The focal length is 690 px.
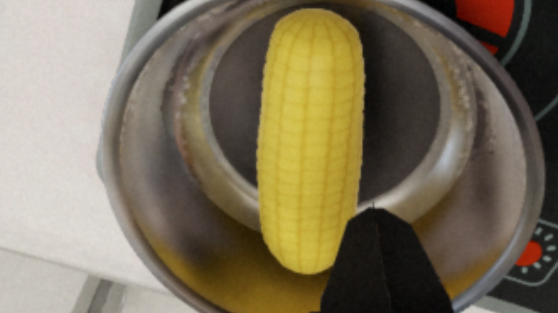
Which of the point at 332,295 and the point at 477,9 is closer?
the point at 332,295

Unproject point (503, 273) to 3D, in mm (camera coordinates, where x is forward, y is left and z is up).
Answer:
(197, -66, -34)

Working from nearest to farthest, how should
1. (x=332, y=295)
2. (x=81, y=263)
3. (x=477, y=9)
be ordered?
(x=332, y=295), (x=477, y=9), (x=81, y=263)

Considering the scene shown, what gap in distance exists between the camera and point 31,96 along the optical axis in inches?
9.27

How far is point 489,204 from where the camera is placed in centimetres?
20.8

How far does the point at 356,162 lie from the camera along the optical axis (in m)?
0.206

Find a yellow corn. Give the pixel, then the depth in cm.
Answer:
[317, 157], 19.4 cm

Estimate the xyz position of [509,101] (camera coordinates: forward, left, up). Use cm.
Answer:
(16.9, -5.8, 1.4)

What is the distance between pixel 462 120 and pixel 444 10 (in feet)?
0.118

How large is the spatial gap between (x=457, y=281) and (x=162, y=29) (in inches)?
4.53

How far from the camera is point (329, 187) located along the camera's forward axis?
20.2cm

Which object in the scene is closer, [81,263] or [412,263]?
[412,263]

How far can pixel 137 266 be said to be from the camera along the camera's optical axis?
272mm

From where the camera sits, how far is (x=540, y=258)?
0.831 ft

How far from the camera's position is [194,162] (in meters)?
0.232

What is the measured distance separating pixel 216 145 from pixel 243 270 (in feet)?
0.140

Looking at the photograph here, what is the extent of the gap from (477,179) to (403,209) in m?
0.032

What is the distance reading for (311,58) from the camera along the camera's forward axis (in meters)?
0.181
